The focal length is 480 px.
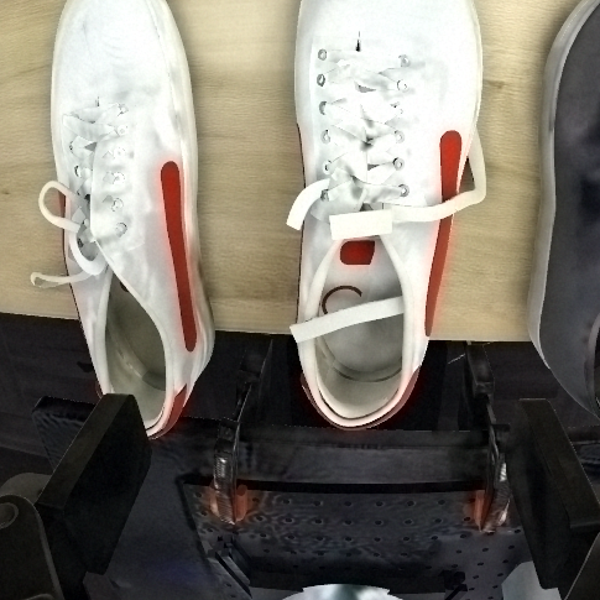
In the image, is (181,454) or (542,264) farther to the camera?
(181,454)

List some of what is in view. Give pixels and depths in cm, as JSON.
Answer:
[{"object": "clamp", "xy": [483, 387], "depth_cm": 35.7}]

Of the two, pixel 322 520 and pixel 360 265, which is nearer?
pixel 360 265

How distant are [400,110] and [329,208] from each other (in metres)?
0.05

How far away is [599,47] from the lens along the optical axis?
0.16 m

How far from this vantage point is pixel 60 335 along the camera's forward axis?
140.2 cm

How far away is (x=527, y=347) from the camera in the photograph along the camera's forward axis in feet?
3.96

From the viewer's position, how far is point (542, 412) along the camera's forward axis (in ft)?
0.28

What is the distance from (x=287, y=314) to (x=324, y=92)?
0.14 metres

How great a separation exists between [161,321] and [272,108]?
0.12m

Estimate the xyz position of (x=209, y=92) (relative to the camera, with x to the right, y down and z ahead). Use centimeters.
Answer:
(-5.0, -10.7, 23.1)

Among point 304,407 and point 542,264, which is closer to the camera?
point 542,264

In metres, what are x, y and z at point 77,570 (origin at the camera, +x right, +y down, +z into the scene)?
(-0.044, 0.051, 0.075)

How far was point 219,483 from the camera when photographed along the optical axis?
1.050ft

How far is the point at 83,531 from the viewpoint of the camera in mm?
78

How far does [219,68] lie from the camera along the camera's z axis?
0.23m

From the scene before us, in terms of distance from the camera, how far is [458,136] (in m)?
0.19

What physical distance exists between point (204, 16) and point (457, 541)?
43.4 centimetres
